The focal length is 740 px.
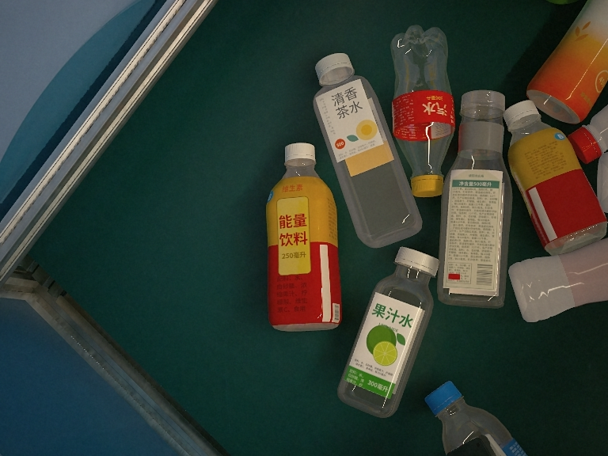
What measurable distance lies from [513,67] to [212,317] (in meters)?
0.396

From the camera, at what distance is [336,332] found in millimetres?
737

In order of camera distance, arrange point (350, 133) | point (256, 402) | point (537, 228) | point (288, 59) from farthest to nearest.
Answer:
point (288, 59) > point (256, 402) > point (350, 133) > point (537, 228)

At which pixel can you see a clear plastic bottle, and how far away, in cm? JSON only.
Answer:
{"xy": [403, 336], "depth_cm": 66.4}

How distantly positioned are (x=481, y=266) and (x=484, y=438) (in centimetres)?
15.9

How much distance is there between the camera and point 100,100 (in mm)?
752

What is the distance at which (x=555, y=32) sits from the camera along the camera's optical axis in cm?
72.3

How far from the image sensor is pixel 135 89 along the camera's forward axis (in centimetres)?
75.1

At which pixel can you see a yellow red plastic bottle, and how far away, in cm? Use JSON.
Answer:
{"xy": [302, 294], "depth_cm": 68.4}

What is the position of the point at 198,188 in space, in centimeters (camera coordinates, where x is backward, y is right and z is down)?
(-80.7, -11.5, -4.3)

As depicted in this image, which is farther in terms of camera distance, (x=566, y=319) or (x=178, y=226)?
(x=178, y=226)

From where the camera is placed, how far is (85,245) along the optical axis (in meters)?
0.836

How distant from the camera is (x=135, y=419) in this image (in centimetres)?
81.9

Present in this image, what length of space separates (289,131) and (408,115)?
14.8 centimetres

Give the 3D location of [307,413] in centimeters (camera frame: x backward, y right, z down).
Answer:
(-73.2, 0.4, 18.3)

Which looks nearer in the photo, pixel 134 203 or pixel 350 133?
pixel 350 133

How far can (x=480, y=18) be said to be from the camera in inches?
29.41

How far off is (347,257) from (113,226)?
272 millimetres

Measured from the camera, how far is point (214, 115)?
0.816 m
